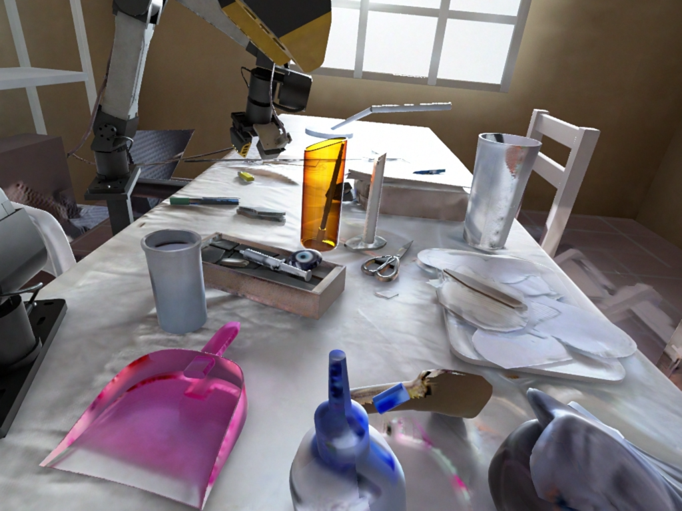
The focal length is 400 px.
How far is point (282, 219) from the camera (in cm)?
79.2
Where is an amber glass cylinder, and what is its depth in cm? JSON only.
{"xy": [321, 229], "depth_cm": 66.9}
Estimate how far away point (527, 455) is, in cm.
29.7
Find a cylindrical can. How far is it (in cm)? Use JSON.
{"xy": [182, 267], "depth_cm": 43.8}
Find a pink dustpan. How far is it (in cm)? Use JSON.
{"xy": [176, 394], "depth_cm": 38.7}
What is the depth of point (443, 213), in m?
0.867
